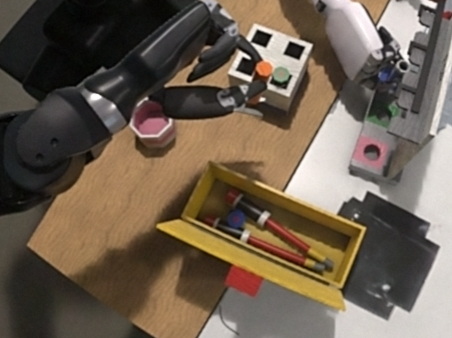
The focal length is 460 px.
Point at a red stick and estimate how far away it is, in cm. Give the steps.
Pixel: (231, 231)
Opposite edges: (204, 218), (323, 270)
Apparent size = sqrt((323 - 204)^2 + (270 - 218)^2) = 130 px
Actual size ≈ 17.0 cm
Depth = focal length * actual size / apparent size = 460 * 17.0 / 130 = 60.2 cm
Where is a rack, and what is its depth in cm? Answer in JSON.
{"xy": [384, 151], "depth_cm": 62.7}
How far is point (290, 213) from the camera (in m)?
0.612
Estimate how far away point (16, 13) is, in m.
1.612
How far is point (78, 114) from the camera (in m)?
0.342
